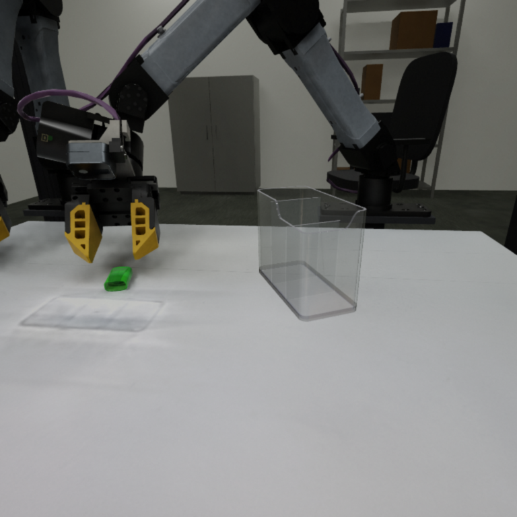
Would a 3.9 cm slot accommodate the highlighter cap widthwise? Yes
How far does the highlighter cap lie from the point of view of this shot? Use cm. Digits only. 40.2
